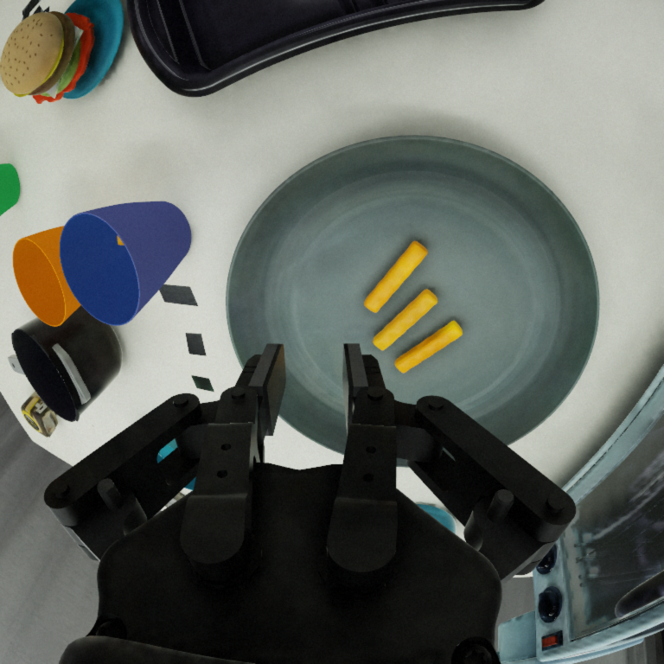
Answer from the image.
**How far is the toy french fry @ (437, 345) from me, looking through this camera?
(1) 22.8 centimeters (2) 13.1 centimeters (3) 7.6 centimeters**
1

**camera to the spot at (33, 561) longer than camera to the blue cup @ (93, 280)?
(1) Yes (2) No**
1

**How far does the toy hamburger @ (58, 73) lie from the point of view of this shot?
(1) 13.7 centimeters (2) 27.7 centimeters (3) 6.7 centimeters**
1

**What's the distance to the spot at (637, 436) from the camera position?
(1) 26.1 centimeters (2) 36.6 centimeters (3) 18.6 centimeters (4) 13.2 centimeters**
3

